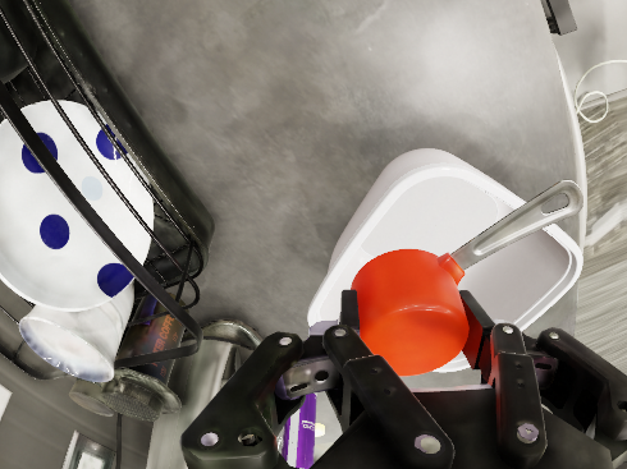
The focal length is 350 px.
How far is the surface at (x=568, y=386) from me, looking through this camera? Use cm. 9.8 cm
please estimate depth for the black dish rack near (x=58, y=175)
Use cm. 14.8 cm
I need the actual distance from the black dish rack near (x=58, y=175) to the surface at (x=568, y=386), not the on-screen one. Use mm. 249 mm
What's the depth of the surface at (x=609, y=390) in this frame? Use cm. 7.1 cm
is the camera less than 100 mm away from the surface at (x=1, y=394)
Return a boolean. False
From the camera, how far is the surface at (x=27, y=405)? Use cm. 29.0 cm
